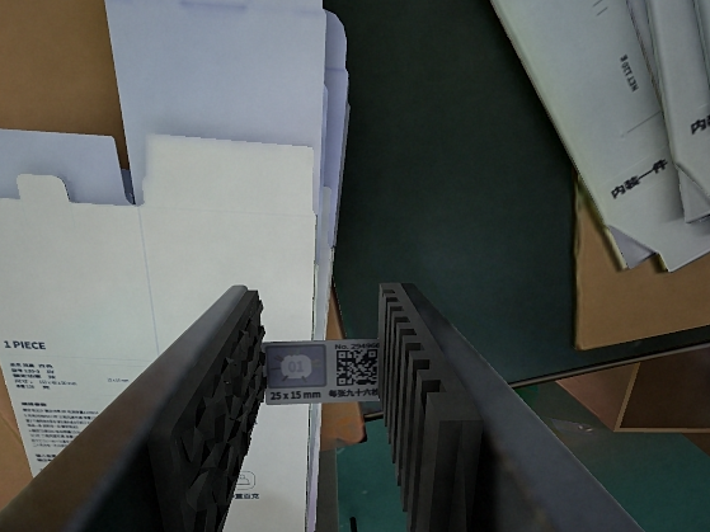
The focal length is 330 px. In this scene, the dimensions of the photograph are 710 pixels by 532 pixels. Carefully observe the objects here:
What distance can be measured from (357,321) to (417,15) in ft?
0.436

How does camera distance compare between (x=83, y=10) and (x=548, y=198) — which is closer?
(x=83, y=10)

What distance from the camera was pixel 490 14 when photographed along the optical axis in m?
0.136

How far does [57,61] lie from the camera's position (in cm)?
12.3

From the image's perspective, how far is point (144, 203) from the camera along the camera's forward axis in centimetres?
10.8

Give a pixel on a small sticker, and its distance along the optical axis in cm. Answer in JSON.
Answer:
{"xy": [297, 377], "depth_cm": 6.8}

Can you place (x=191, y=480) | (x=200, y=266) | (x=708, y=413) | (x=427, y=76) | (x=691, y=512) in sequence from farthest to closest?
(x=691, y=512) > (x=708, y=413) > (x=427, y=76) > (x=200, y=266) > (x=191, y=480)

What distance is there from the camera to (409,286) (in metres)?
0.065

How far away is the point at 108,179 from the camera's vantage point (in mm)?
107

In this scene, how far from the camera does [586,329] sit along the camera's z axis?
17.5cm

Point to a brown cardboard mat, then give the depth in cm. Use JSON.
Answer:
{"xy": [603, 281], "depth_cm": 16.8}

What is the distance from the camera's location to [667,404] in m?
0.568

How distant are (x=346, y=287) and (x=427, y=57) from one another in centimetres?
10.4

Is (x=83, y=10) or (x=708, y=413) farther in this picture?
(x=708, y=413)

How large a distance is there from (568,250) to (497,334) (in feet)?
0.174

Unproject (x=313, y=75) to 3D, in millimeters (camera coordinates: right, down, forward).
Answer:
(-13, -57, 100)

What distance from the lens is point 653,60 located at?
0.136 m

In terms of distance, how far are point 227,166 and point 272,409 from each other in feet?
0.321

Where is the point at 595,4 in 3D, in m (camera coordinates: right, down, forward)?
(0.090, -0.098, 0.131)
